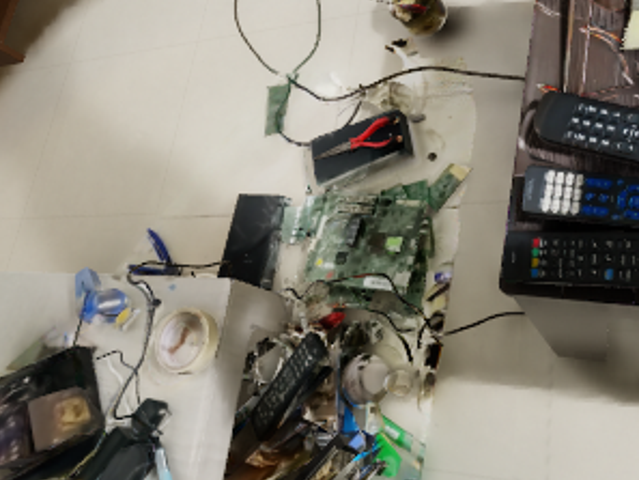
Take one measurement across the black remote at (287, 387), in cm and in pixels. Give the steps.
Actual size ≈ 16.9 cm
Opposite edges: (256, 432), (322, 339)
Size in the image = √((322 − 256)² + (432 − 339)²) = 114 px
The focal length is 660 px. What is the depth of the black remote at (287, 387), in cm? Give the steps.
Depth = focal length × actual size ÷ size in the image = 660 × 16.9 ÷ 114 = 97.8 cm
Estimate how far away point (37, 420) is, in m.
0.91
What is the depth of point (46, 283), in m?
1.08
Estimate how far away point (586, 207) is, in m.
0.56
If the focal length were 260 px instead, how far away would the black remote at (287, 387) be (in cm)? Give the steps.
Depth = focal length × actual size ÷ size in the image = 260 × 16.9 ÷ 114 = 38.5 cm
